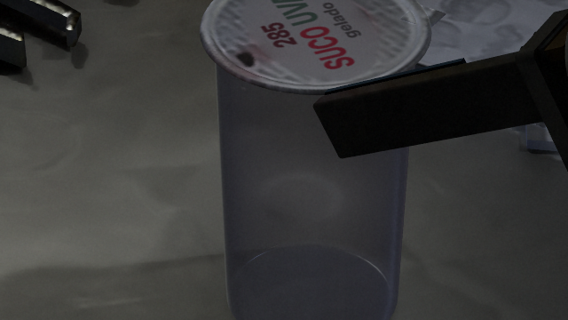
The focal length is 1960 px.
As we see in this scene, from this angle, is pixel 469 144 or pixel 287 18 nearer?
pixel 287 18

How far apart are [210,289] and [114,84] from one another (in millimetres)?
138

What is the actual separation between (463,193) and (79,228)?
0.485 feet

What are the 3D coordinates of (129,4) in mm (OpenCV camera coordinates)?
(-68, -69, 864)

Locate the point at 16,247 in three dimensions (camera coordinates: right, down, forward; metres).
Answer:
(-0.099, 0.032, 0.727)

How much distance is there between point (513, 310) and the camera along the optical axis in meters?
0.699

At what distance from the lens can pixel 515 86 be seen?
1.768 ft

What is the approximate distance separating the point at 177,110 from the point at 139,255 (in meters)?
0.094

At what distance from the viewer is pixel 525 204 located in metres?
0.749

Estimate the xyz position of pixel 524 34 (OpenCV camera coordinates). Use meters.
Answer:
(0.102, -0.053, 0.833)

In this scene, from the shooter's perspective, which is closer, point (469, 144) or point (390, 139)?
point (390, 139)

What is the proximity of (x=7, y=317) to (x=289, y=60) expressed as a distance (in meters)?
0.152

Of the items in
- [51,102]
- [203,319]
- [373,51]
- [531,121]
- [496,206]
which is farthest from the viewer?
[51,102]

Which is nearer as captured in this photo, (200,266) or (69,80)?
(200,266)

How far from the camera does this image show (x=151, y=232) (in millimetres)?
735

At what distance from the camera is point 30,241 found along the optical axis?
2.396ft

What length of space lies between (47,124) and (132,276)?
0.342 feet

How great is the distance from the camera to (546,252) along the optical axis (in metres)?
0.725

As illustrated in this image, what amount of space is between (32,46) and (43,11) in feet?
0.053

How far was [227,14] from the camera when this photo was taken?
64.4cm

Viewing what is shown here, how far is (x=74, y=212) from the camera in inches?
29.30

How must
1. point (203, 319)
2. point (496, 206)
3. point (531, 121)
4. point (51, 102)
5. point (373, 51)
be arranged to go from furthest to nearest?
point (51, 102) → point (496, 206) → point (203, 319) → point (373, 51) → point (531, 121)

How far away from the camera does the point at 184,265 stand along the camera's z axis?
0.719 meters
